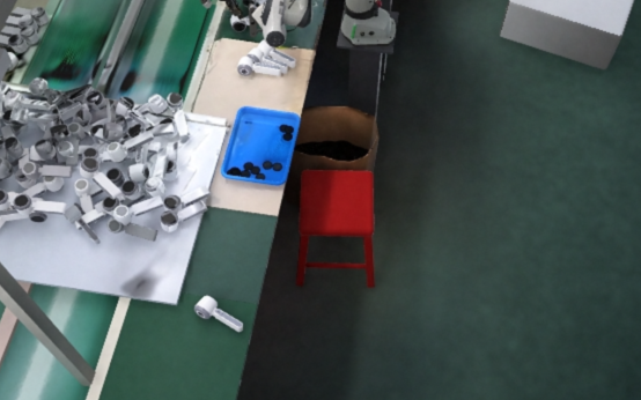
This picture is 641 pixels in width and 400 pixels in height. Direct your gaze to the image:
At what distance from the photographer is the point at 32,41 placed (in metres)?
3.067

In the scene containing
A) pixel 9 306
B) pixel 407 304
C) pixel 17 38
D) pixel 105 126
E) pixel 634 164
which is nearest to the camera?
pixel 9 306

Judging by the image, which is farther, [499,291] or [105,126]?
[499,291]

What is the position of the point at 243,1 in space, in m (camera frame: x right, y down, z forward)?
(-0.323, -0.832, 3.147)

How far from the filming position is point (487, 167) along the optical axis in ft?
12.010

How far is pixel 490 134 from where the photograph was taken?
376.0cm

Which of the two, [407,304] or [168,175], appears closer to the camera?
[168,175]

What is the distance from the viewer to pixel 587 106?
384.5 cm

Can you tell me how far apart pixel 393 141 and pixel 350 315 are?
0.959 meters

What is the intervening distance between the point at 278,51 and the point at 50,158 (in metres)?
0.961

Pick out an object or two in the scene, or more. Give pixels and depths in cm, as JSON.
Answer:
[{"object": "red stool", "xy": [333, 207], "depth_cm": 300.7}, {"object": "blue tray", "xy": [251, 139], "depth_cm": 281.9}, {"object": "dryer", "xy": [20, 42], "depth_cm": 302.1}]

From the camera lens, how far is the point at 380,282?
334.9 centimetres

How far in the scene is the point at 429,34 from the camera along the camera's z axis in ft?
13.487

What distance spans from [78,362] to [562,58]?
9.778 feet

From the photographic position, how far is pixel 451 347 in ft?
10.464

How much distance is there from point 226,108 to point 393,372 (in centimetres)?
129.9

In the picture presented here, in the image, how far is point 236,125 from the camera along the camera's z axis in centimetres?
282.1

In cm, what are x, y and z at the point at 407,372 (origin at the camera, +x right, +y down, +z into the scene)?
(36.8, 72.9, 313.5)
